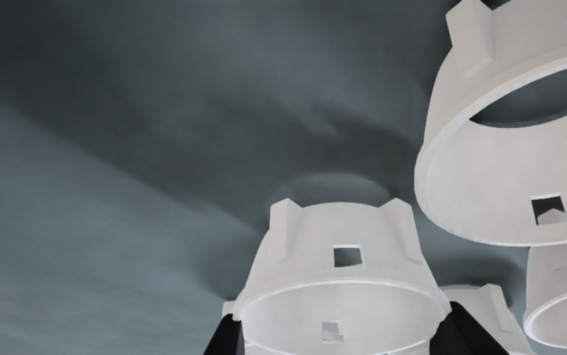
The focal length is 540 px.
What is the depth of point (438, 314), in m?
0.096
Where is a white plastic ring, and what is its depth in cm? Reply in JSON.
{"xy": [283, 270], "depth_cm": 8.6}
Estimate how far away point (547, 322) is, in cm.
11.6
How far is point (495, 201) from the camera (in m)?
0.081
